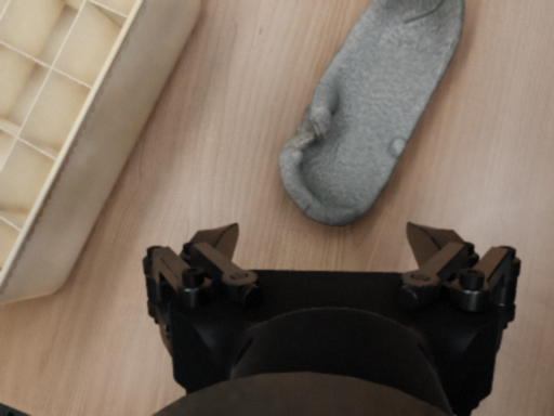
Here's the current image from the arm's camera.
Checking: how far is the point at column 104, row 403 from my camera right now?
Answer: 34.5cm.
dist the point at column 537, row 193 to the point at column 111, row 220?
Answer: 30.9cm.
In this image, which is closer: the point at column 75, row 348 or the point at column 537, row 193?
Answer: The point at column 537, row 193.
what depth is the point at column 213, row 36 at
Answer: 35.3cm.
